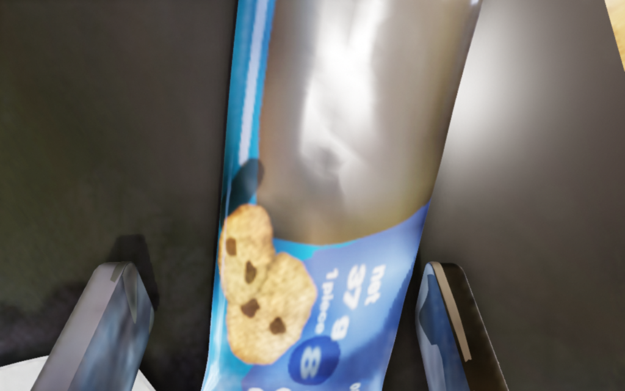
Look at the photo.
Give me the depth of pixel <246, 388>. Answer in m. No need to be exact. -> approx. 0.09 m
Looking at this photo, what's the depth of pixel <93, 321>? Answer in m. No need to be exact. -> approx. 0.07 m
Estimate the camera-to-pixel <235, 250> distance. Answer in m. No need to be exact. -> approx. 0.08 m
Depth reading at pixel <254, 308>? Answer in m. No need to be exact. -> approx. 0.08 m
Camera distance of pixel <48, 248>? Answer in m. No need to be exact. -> approx. 0.10 m
